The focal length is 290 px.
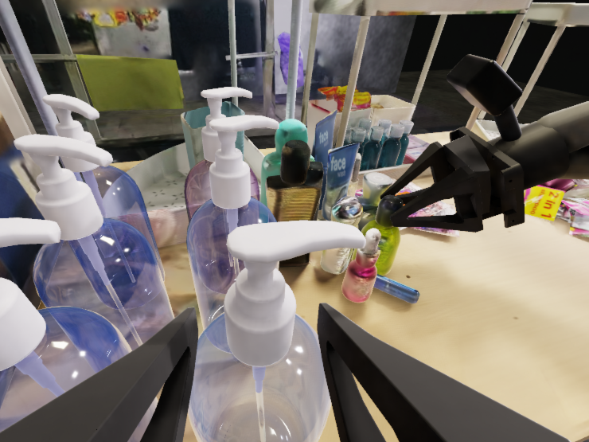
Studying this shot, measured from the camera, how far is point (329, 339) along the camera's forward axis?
0.319 feet

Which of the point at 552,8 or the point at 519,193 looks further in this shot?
the point at 552,8

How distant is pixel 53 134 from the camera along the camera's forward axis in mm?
252

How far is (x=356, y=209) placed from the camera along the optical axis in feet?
1.040

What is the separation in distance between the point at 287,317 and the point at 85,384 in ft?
0.196

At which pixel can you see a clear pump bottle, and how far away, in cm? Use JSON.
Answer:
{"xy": [278, 421], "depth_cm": 10.4}

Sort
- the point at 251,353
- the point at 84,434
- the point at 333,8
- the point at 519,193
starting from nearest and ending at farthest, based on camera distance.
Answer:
the point at 84,434 < the point at 251,353 < the point at 519,193 < the point at 333,8

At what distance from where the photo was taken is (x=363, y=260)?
0.295m

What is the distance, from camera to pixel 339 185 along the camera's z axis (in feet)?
1.361

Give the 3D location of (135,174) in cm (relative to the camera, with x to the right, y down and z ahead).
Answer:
(-25.2, -7.3, 43.2)

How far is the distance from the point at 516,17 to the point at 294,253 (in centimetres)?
61.5

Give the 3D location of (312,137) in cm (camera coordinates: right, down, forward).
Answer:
(3.2, -17.0, 61.3)

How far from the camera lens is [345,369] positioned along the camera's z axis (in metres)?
0.098

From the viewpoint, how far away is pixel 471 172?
0.268 meters

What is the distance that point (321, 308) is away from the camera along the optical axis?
0.109 meters

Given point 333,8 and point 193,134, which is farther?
point 333,8

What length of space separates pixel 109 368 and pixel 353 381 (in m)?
0.074

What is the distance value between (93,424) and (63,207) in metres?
0.136
